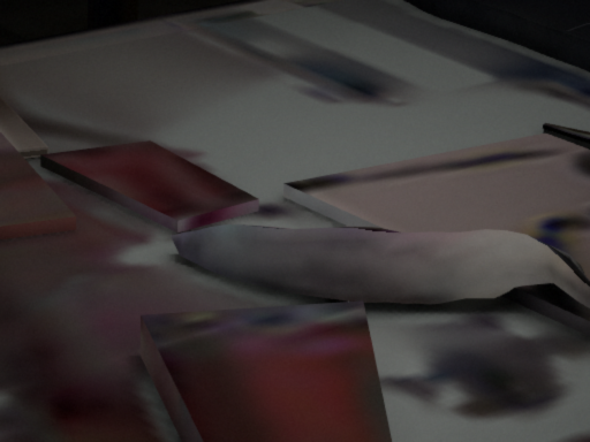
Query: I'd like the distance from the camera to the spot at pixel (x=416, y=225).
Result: Around 1.34 meters
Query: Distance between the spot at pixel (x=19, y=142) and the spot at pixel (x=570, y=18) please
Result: Around 0.44 meters
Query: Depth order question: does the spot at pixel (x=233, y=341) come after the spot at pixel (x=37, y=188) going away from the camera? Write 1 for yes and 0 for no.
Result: 0
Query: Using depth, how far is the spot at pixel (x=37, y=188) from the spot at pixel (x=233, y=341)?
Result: Around 0.26 meters
